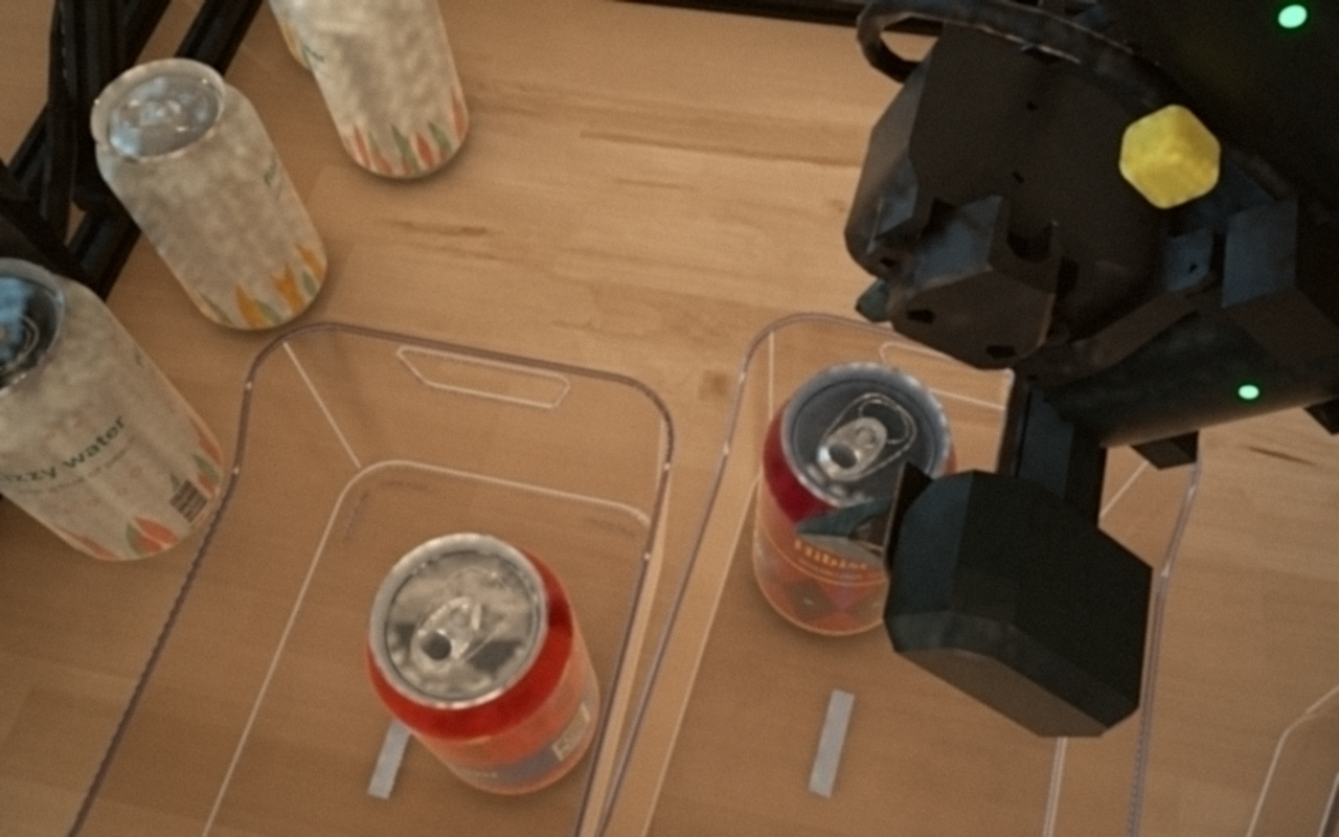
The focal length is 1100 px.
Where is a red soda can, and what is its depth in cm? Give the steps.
Location: (463, 685)
Endpoints: (414, 735), (562, 586)
Size in the image = √((562 − 414)² + (735 − 586)²) = 210 px
True size ≈ 6.3 cm
Distance = focal length × true size ÷ size in the image = 1100 × 6.3 ÷ 210 = 33.0 cm
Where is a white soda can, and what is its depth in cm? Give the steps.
Location: (220, 233)
Endpoints: (127, 72), (301, 311)
Size in the image = √((301 − 127)² + (311 − 72)²) = 296 px
True size ≈ 12.5 cm
Distance = focal length × true size ÷ size in the image = 1100 × 12.5 ÷ 296 = 46.5 cm
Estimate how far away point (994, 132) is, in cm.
22.6
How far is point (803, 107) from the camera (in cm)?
59.4
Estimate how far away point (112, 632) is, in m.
0.467
